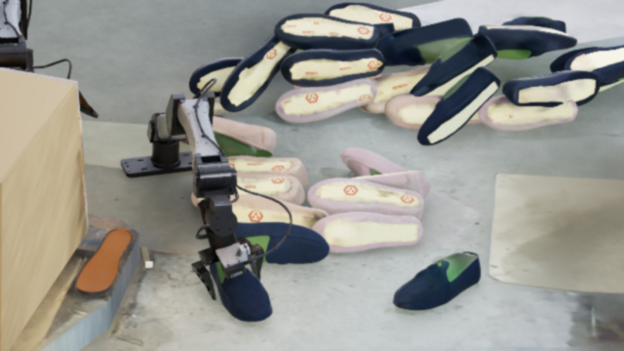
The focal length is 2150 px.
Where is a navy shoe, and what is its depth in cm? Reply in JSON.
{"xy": [435, 277], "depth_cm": 448.3}
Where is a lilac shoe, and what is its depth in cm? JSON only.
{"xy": [399, 230], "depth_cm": 467.5}
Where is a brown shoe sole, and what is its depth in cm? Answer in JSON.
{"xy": [109, 261], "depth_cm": 446.3}
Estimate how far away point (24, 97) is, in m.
4.125
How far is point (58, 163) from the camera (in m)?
4.182
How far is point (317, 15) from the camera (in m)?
5.185
